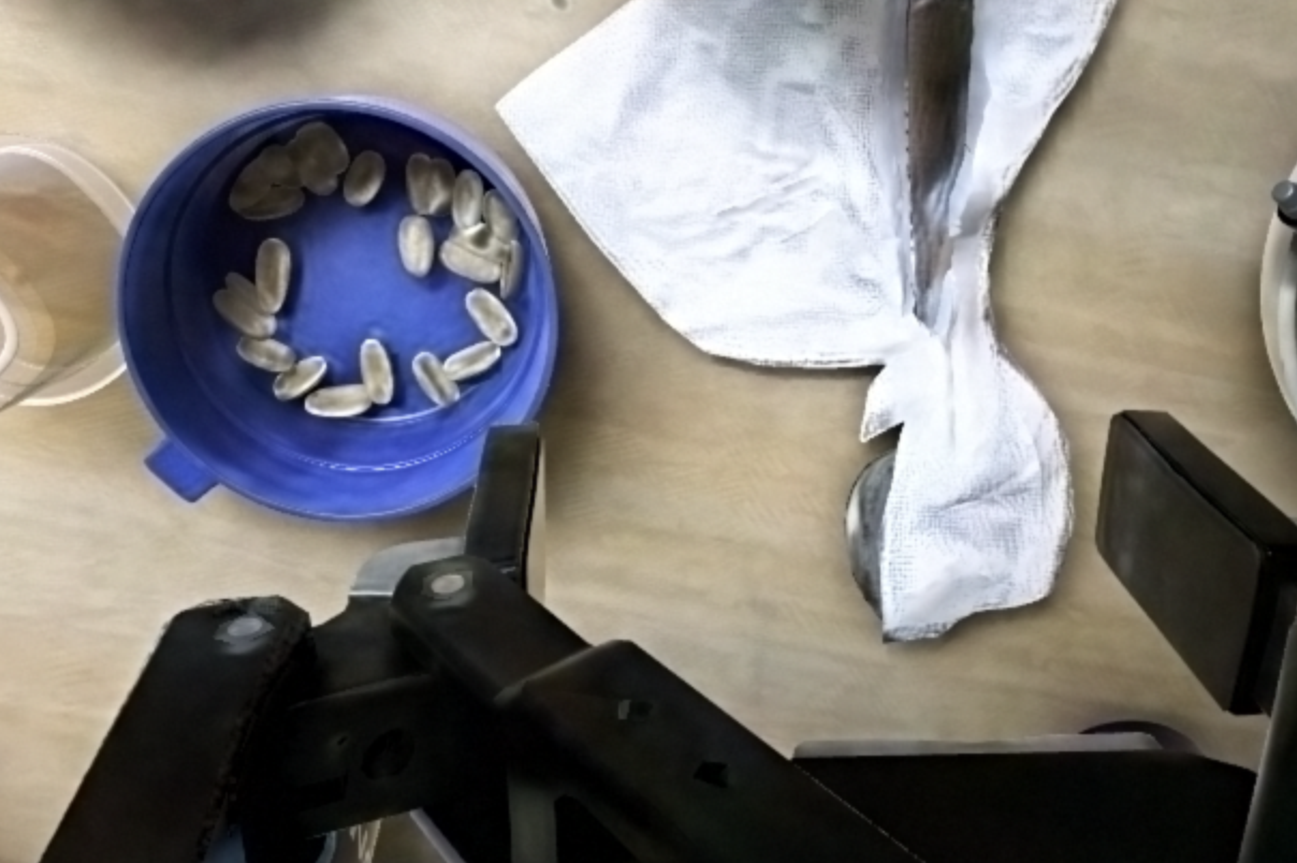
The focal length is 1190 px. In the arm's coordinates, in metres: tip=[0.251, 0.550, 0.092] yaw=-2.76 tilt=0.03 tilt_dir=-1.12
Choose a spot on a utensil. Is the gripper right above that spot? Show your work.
Utensil: pixel (928, 162)
Spot straight below the gripper: (704, 217)
Offset right in the picture: about 0.058 m
Offset up in the picture: about 0.016 m
Picture right, in the arm's axes = (cos(yaw), sin(yaw)) = (cos(-2.76), sin(-2.76)) = (-0.928, -0.372)
Picture up, in the arm's axes = (-sin(yaw), cos(yaw)) = (0.372, -0.928)
Move = offset right * picture right + offset up * picture up = 0.058 * (-0.928, -0.372) + 0.016 * (0.372, -0.928) = (-0.048, -0.036) m
Goal = tip + move = (0.251, 0.550) + (-0.048, -0.036) = (0.203, 0.514) m
Distance to move = sqrt((-0.048)^2 + (-0.036)^2) = 0.060 m
Lined up (within 0.02 m)? 0.060 >= 0.02, so no
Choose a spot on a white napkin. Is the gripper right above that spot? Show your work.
White napkin: pixel (806, 254)
Spot straight below the gripper: (704, 217)
Offset right in the picture: about 0.029 m
Offset up in the picture: about -0.012 m
Picture right, in the arm's axes = (cos(yaw), sin(yaw)) = (cos(-2.76), sin(-2.76)) = (-0.928, -0.372)
Picture up, in the arm's axes = (-sin(yaw), cos(yaw)) = (0.372, -0.928)
Move = offset right * picture right + offset up * picture up = 0.029 * (-0.928, -0.372) + (-0.012) * (0.372, -0.928) = (-0.031, 0.000) m
Goal = tip + move = (0.251, 0.550) + (-0.031, 0.000) = (0.220, 0.550) m
Distance to move = sqrt((-0.031)^2 + 0.000^2) = 0.031 m
Lined up (within 0.02 m)? 0.031 >= 0.02, so no
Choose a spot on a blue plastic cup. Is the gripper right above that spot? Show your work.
Blue plastic cup: pixel (213, 413)
Spot straight below the gripper: (704, 217)
Offset right in the picture: about -0.132 m
Offset up in the picture: about -0.044 m
Picture right, in the arm's axes = (cos(yaw), sin(yaw)) = (cos(-2.76), sin(-2.76)) = (-0.928, -0.372)
Picture up, in the arm's axes = (-sin(yaw), cos(yaw)) = (0.372, -0.928)
Move = offset right * picture right + offset up * picture up = -0.132 * (-0.928, -0.372) + (-0.044) * (0.372, -0.928) = (0.106, 0.090) m
Goal = tip + move = (0.251, 0.550) + (0.106, 0.090) = (0.357, 0.640) m
Distance to move = sqrt(0.106^2 + 0.090^2) = 0.139 m
Lined up (within 0.02 m)? 0.139 >= 0.02, so no
